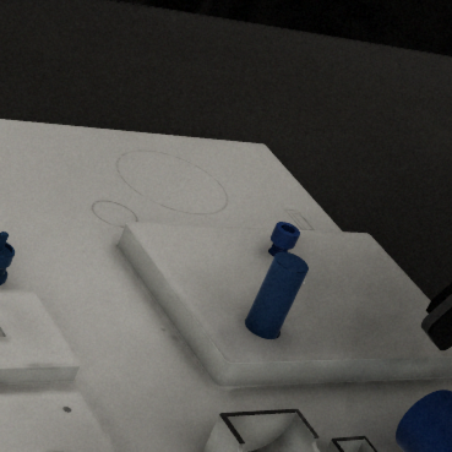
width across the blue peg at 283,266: 0.6 inches.
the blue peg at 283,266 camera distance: 24.5 inches.
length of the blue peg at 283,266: 1.5 inches.
